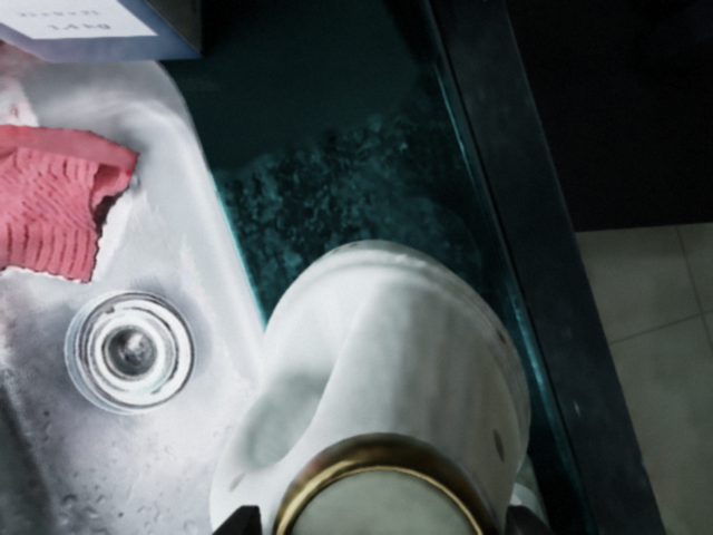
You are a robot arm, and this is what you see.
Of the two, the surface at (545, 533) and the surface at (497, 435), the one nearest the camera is the surface at (545, 533).
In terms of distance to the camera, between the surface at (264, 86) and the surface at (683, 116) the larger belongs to the surface at (683, 116).
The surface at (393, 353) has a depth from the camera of 12.7 centimeters.
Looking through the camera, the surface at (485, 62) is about 35.6 centimeters away.
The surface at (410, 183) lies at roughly 38.2 centimeters from the camera.
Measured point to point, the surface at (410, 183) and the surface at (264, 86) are 9.8 centimeters apart.
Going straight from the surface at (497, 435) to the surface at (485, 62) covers 27.2 centimeters.
